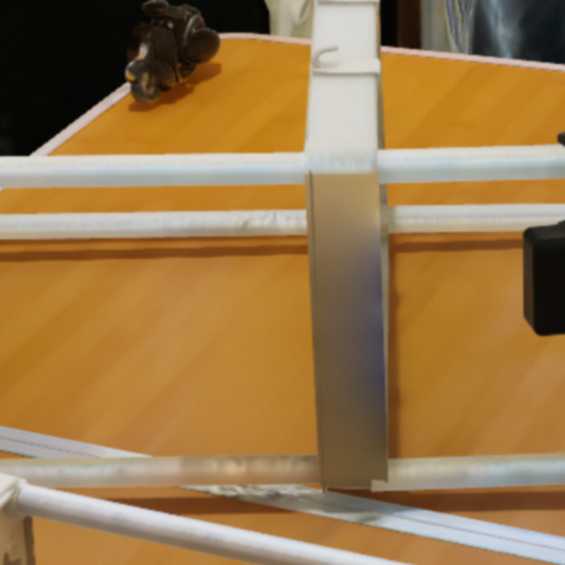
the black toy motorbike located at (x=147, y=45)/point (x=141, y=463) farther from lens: the black toy motorbike located at (x=147, y=45)
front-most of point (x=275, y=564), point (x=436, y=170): point (x=275, y=564)
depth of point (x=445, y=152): 42.0 inches
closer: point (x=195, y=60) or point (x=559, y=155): point (x=559, y=155)
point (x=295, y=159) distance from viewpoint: 42.1 inches
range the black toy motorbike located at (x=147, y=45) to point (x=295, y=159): 23.3 inches
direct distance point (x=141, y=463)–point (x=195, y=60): 22.9 inches
